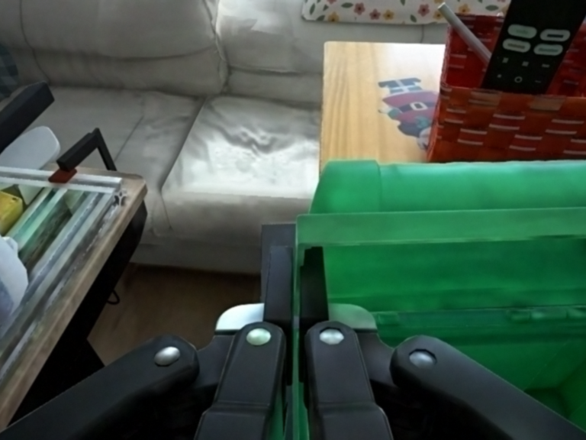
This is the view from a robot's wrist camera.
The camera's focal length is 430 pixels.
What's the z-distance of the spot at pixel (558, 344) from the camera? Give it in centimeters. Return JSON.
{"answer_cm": 18.3}
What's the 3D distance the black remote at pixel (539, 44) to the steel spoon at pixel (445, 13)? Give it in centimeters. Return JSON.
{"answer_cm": 11.2}
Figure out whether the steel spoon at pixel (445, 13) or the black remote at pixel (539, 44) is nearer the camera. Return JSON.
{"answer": "black remote"}
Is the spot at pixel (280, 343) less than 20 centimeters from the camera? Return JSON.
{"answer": true}
